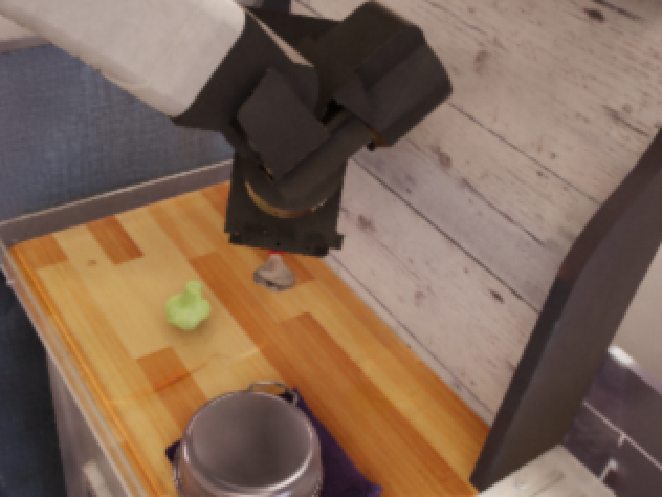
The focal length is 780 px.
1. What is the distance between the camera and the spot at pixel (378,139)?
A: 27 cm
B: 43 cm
B
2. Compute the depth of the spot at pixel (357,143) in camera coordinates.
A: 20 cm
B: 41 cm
B
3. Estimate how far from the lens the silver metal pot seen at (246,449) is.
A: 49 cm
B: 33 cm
A
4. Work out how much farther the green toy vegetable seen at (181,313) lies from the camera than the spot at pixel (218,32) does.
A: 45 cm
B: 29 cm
B
